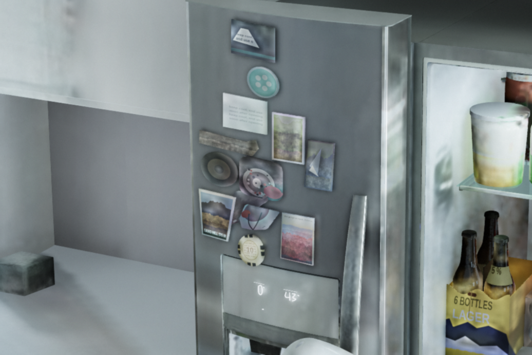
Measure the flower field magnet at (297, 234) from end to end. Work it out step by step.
Actual size: about 8.9 cm
Edges: (296, 262), (298, 214)
Size in pixels = sqrt((298 - 296)^2 + (262 - 214)^2) = 48 px
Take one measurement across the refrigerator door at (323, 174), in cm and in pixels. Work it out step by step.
Actual size: about 41.7 cm
Edges: (191, 174), (412, 174)
Size in pixels = 412 - 191 = 221 px
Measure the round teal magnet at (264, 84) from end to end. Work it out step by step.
Actual size: about 6.4 cm
Edges: (250, 69), (275, 95)
Size in pixels = sqrt((275 - 250)^2 + (95 - 69)^2) = 36 px
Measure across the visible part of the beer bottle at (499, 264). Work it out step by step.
Actual size: about 11.6 cm
Edges: (499, 234), (499, 298)
Size in pixels = 298 - 234 = 64 px
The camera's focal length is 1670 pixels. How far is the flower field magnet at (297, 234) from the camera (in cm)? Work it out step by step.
Distance from the camera = focal length * actual size / size in pixels = 1670 * 8.9 / 48 = 309.6 cm
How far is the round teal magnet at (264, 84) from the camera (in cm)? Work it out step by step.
Distance from the camera = focal length * actual size / size in pixels = 1670 * 6.4 / 36 = 296.9 cm
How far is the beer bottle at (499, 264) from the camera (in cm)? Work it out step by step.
Distance from the camera = focal length * actual size / size in pixels = 1670 * 11.6 / 64 = 302.7 cm
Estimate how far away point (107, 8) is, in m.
3.547
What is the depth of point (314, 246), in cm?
294.7
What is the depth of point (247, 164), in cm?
297.7
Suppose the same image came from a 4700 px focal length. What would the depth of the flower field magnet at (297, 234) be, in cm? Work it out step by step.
Distance from the camera = focal length * actual size / size in pixels = 4700 * 8.9 / 48 = 871.5 cm
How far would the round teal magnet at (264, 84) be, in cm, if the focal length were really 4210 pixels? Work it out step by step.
Distance from the camera = focal length * actual size / size in pixels = 4210 * 6.4 / 36 = 748.4 cm
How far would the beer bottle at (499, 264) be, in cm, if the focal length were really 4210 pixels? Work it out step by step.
Distance from the camera = focal length * actual size / size in pixels = 4210 * 11.6 / 64 = 763.1 cm
